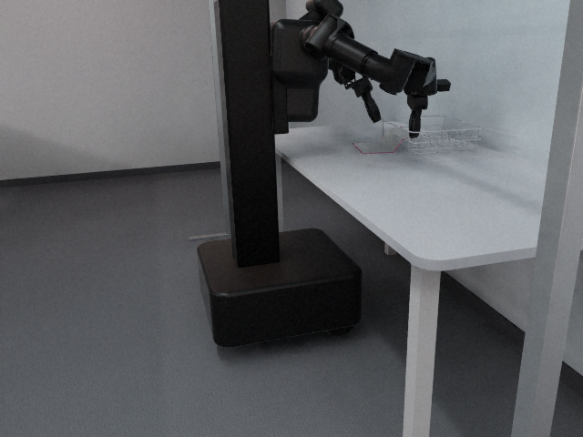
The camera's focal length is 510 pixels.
How much further from the lens than point (234, 421) is the white dish cloth seen at (391, 138)?
around 1.6 ft

How much further from the lens than point (424, 423) is point (562, 46)?
around 1.2 ft

How much further from the lens than point (536, 291) is point (86, 256)?
around 8.2 ft

Point (509, 32) is how far from the camera?
around 6.2 ft

Compute the depth of point (8, 368) in camera coordinates.
around 6.6 ft

Quick check: how far is the white dish cloth seen at (391, 138) from point (424, 423)?
around 4.0 ft

